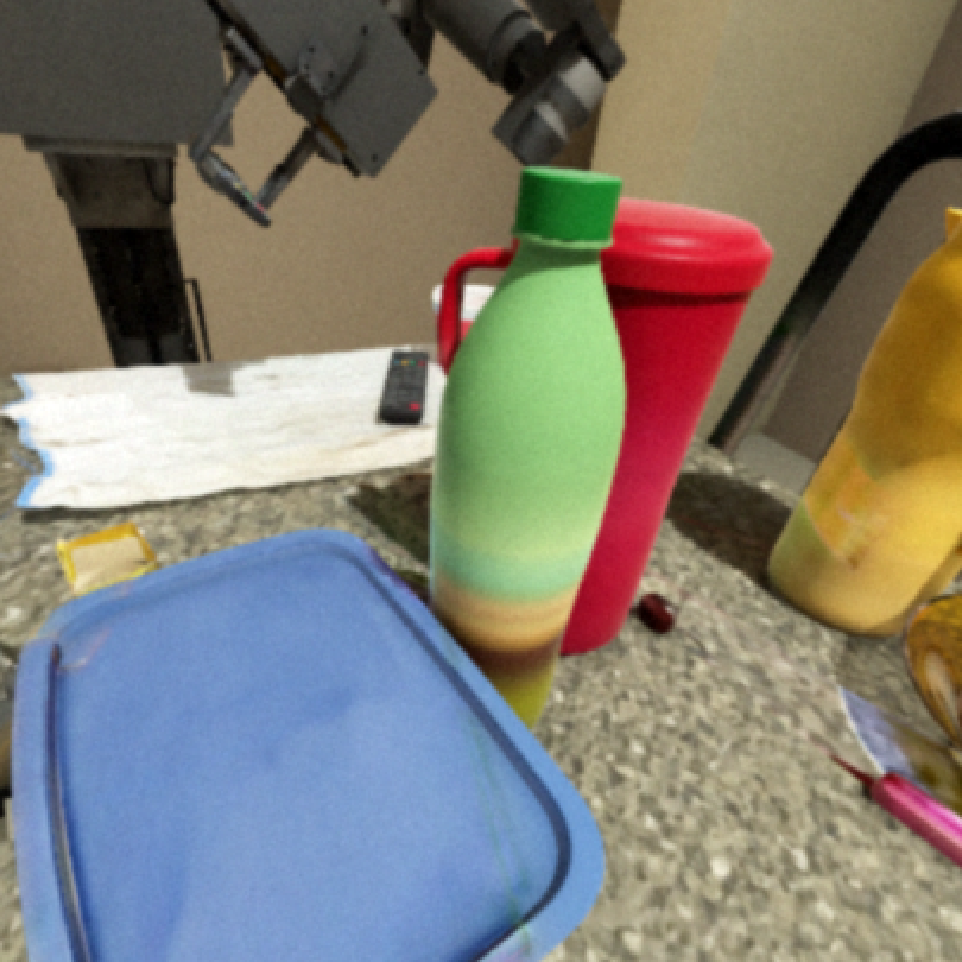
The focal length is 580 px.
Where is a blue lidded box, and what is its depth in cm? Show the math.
Pixel: (307, 827)
Edges: (16, 876), (576, 790)
Apparent span = sqrt((576 - 16)**2 + (876 - 790)**2) = 567 px
True span ~ 16.8 cm
Distance = focal length * true span / apparent span = 580 * 16.8 / 567 = 17.2 cm
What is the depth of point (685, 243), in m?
0.211
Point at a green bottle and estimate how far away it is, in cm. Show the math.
Pixel: (530, 495)
Edges: (434, 460), (610, 490)
Apparent span = sqrt((610 - 434)**2 + (490 - 460)**2) = 179 px
True span ~ 6.5 cm
Distance = focal length * true span / apparent span = 580 * 6.5 / 179 = 21.1 cm
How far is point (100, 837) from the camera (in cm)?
17.7
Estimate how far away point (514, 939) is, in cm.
16.1
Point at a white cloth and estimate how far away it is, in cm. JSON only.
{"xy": [305, 397], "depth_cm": 60.3}
